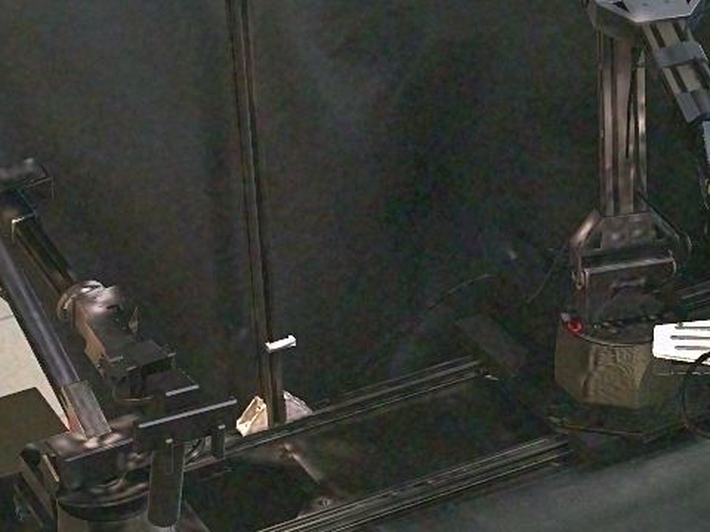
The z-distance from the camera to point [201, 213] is 7.2 ft.
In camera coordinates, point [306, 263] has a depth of 7.5 ft.
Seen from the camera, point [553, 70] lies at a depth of 7.9 ft.
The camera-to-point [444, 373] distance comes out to 7.7 ft.
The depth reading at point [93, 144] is 7.1 ft.
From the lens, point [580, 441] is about 7.2 ft away.
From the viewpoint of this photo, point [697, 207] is 8.0 ft away.
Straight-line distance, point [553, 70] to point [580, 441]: 1.4 ft.
